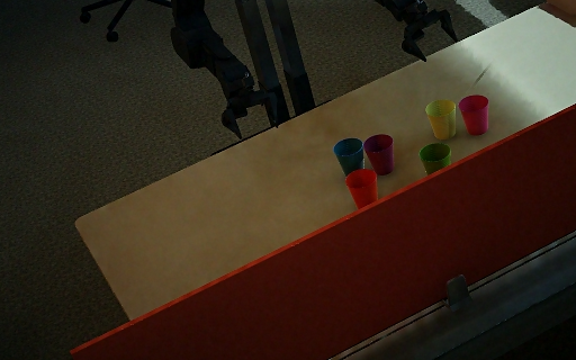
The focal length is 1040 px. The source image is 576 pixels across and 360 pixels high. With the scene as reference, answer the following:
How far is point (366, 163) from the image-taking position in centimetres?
267.8

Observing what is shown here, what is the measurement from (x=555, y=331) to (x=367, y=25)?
6.935 ft

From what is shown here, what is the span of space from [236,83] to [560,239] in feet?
3.084

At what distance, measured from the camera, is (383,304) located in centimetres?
204.8

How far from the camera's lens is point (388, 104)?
9.433 feet

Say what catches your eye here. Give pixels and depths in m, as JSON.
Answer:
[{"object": "blue plastic cup", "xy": [343, 153], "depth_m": 2.655}, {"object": "pink plastic cup", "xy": [471, 110], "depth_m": 2.682}, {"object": "red-orange plastic cup", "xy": [366, 185], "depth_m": 2.541}, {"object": "yellow plastic cup", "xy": [446, 123], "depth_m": 2.639}, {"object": "purple plastic cup", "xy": [380, 142], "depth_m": 2.631}]

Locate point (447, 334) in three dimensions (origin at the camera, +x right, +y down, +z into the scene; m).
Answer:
(0.317, 0.308, 2.073)

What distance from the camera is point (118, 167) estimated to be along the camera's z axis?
14.092 ft

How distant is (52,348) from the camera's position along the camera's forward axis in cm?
349.3

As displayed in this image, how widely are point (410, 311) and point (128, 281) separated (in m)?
0.764

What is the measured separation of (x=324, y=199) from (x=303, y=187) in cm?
8.7

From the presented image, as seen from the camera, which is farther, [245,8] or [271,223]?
[245,8]

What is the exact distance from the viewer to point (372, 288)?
201.6 cm

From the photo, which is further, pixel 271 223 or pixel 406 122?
pixel 406 122

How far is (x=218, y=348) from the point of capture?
75.62 inches

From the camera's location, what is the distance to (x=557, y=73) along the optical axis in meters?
2.800

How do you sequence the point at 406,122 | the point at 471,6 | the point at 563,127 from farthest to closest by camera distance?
the point at 471,6 > the point at 406,122 > the point at 563,127

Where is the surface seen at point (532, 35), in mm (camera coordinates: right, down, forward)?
(700, -414, 2983)
